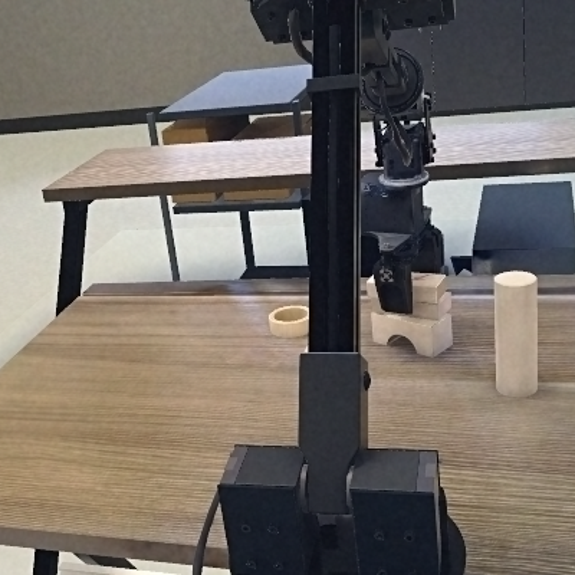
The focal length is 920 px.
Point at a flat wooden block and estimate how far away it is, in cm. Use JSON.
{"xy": [421, 292], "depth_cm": 77.4}
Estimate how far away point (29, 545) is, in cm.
63.6
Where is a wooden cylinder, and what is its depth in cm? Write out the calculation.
Position in the image: (511, 341)
Edges: (516, 272), (516, 396)
Size in pixels = 396 − 272 = 124 px
Real size ≈ 9.5 cm
Distance = focal length × real size / size in pixels = 920 × 9.5 / 124 = 70.5 cm
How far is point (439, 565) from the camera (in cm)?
37.7
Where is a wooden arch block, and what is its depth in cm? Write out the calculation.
Position in the image: (411, 328)
Edges: (372, 334), (452, 335)
Size in pixels = √((452 − 372)² + (335 − 334)²) = 80 px
Real size ≈ 6.8 cm
Distance = focal length × real size / size in pixels = 920 × 6.8 / 80 = 78.2 cm
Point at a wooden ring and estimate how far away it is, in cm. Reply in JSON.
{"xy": [296, 324], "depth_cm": 84.9}
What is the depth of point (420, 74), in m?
0.654
